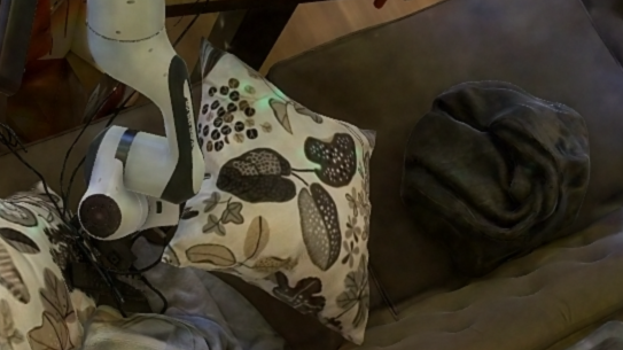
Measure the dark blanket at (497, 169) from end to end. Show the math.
Actual size ≈ 36.6 cm
Endpoints: (450, 88), (540, 242)
Size in pixels = sqrt((540 - 450)^2 + (242 - 88)^2) = 178 px
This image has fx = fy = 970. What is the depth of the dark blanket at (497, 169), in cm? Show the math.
Depth = focal length * actual size / size in pixels = 970 * 36.6 / 178 = 199.4 cm
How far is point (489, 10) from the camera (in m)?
2.195
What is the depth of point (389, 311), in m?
1.930
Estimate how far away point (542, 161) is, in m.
1.860
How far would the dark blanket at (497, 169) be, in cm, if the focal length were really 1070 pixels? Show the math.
Depth = focal length * actual size / size in pixels = 1070 * 36.6 / 178 = 220.0 cm
